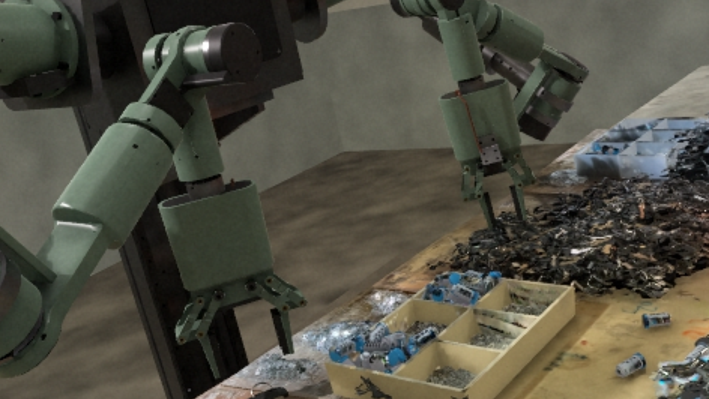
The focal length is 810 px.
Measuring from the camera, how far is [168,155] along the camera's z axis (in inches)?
28.75

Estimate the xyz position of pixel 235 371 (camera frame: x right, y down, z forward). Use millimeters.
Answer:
(-218, 317, 1522)

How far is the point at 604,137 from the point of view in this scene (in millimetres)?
1539

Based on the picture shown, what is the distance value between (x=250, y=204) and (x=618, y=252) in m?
0.471

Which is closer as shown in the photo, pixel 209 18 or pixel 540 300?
pixel 540 300

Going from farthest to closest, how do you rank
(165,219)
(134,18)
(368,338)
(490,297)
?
1. (134,18)
2. (490,297)
3. (368,338)
4. (165,219)

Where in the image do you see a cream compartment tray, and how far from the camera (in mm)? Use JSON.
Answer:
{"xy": [410, 374], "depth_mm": 859}

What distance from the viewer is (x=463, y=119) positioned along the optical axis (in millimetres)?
1110

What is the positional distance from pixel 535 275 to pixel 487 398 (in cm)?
28.1

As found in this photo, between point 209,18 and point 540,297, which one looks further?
point 209,18

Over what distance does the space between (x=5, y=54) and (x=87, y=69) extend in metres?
0.093

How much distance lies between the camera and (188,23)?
43.23 inches

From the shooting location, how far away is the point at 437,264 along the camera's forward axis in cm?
118.6

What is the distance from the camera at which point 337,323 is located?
3.502ft

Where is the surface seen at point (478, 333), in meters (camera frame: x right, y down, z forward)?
(0.145, 0.157, 0.935)

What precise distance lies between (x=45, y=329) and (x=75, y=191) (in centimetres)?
11.6

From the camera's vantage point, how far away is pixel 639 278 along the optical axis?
96.0 cm

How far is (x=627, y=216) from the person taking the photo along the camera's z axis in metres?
1.107
